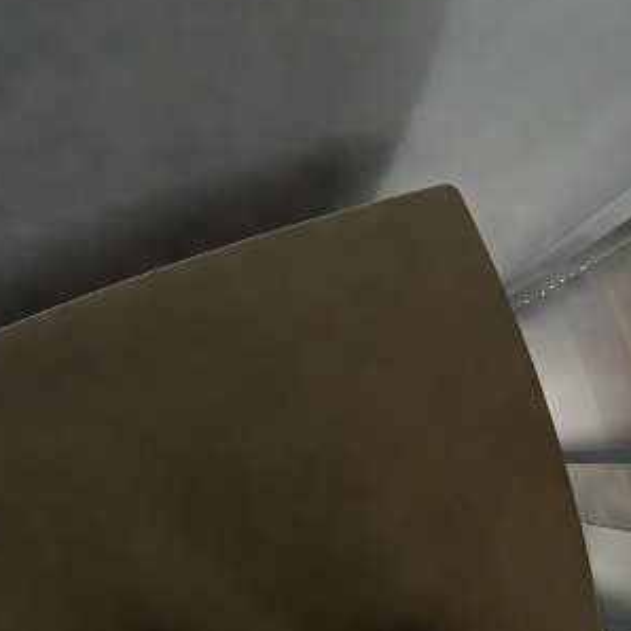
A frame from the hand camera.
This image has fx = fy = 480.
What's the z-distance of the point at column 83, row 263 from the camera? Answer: 10.8cm.
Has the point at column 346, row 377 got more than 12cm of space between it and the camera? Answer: No.
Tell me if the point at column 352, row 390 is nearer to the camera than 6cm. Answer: No.
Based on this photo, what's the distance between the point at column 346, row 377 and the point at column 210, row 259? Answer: 3.4cm.
